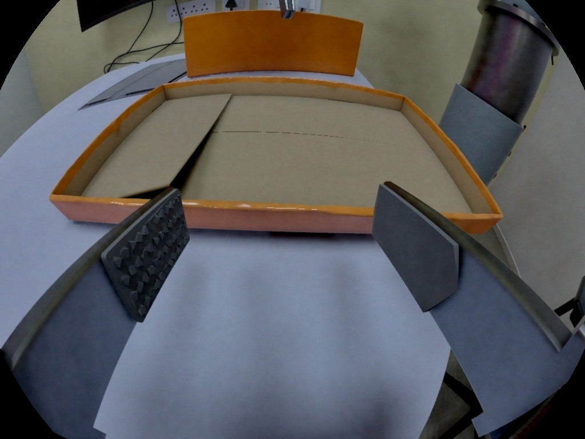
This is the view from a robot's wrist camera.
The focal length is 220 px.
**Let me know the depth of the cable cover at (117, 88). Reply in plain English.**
The camera is 39.0 cm from the cable cover at (117, 88).

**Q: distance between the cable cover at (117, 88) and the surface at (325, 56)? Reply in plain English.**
Estimated: 55.2 cm.

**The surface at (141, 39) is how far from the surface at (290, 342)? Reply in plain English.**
Just about 127.4 cm.

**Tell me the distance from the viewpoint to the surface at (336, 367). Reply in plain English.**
About 9.5 cm from the camera.

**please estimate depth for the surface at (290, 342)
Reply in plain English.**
I'd say 10.3 cm.

